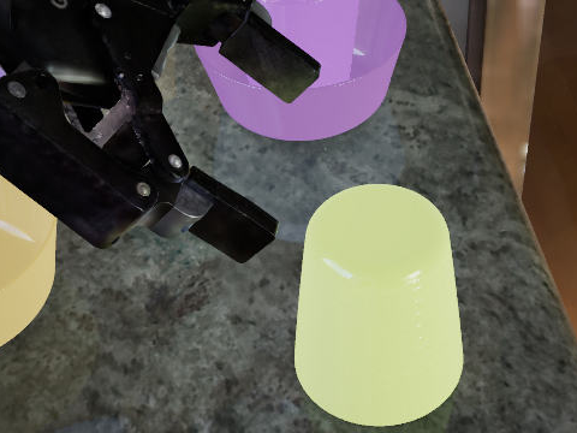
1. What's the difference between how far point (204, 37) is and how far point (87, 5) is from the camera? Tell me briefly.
7.3 cm more distance.
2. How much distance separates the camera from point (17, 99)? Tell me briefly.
Close to 30.5 cm.
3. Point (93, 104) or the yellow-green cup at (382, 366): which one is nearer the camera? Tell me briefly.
That would be point (93, 104).
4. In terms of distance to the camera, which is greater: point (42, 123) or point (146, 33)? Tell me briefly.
I think point (146, 33).
